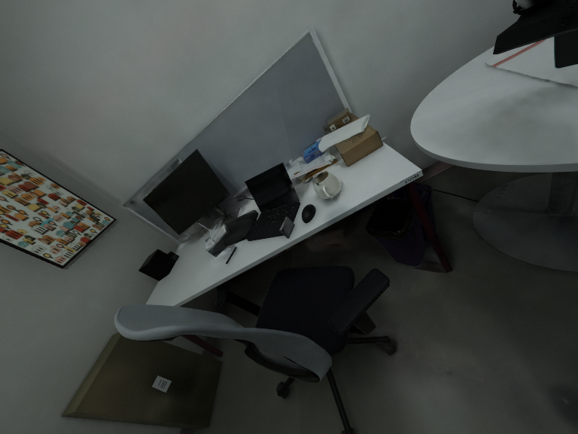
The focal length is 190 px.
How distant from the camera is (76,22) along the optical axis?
982mm

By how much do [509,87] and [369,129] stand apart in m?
0.455

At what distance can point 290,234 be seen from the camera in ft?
2.878

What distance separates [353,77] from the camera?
3.778 ft

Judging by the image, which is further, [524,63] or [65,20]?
[65,20]

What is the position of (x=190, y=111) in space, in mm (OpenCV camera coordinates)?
(-625, -673, 1234)

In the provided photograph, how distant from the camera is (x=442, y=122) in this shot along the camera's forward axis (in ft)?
2.496

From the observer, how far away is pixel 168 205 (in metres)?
1.327

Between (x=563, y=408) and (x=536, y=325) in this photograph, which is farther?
(x=536, y=325)

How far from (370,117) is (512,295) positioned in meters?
1.186

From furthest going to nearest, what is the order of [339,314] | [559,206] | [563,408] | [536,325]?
1. [559,206]
2. [536,325]
3. [563,408]
4. [339,314]

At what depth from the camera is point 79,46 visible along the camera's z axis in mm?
1035

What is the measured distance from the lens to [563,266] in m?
0.821

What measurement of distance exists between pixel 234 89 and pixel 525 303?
179.2 cm

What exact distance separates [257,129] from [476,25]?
1.304 meters

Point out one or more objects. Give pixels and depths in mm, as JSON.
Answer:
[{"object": "cream mug", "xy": [325, 183], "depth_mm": 819}, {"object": "laptop", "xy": [264, 187], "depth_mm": 1088}, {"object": "desk chair", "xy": [327, 305], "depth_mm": 821}, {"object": "white envelope", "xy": [323, 144], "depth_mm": 1106}, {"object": "bin", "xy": [396, 225], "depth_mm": 1231}, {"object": "small brown cardboard box", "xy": [345, 117], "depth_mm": 1105}]

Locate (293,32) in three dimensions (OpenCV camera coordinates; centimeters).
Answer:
(2.6, -97.3, 102.5)

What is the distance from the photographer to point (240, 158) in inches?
54.41
